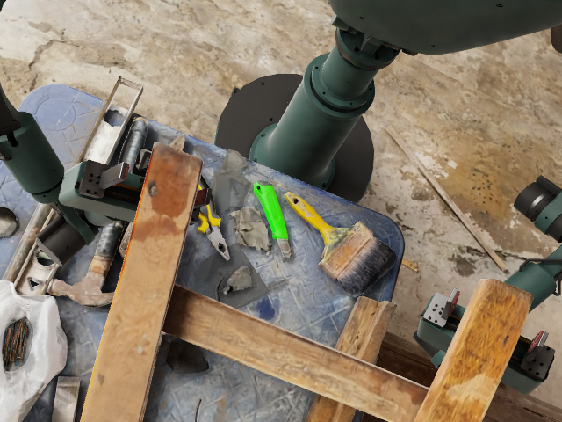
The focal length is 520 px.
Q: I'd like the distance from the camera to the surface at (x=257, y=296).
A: It's 92.0 cm away.
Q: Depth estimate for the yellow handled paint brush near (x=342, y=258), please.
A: 95.9 cm.
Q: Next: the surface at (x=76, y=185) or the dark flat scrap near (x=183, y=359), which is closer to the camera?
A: The surface at (x=76, y=185) is the nearer one.
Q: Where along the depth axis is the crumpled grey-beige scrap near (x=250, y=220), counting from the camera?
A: Close to 96.1 cm.
